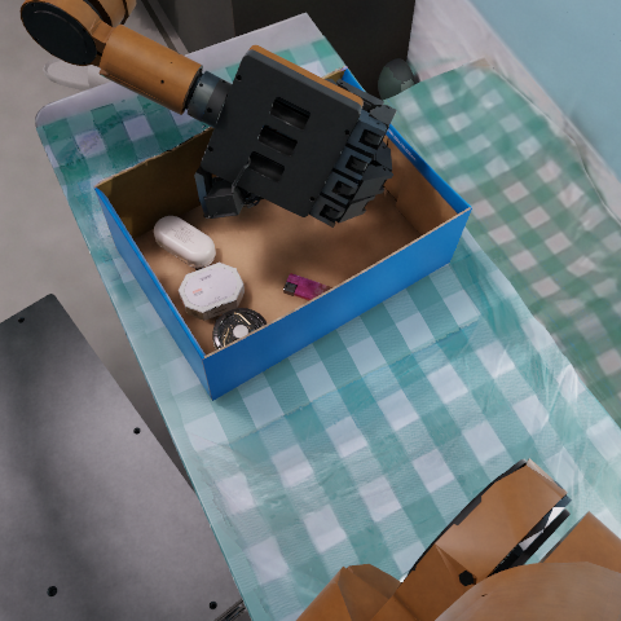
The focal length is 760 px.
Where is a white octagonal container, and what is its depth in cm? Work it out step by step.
Location: (199, 287)
Edges: (182, 302), (241, 279)
Apparent span = sqrt((241 - 182)^2 + (302 - 279)^2) = 63 px
Physical span ≈ 6.8 cm
Distance = focal length * physical span / apparent span = 760 * 6.8 / 63 = 82.0 cm
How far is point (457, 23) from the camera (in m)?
1.55
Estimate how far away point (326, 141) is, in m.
0.71
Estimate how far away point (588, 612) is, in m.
0.20
